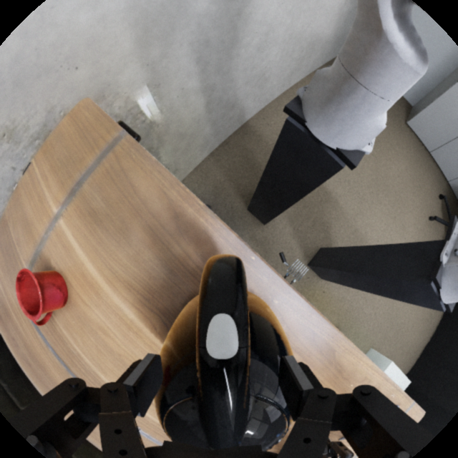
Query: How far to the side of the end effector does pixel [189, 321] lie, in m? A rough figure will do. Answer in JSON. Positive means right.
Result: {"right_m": -0.03}
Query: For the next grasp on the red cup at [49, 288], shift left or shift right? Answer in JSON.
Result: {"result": "left"}
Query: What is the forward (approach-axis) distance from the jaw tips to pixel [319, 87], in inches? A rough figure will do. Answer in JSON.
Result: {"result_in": 4}
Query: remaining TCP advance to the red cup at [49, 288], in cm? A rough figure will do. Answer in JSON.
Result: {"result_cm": 14}
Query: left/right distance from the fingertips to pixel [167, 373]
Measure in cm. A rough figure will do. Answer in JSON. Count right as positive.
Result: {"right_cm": -4}
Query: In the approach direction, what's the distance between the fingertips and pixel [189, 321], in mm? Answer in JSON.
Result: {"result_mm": 81}
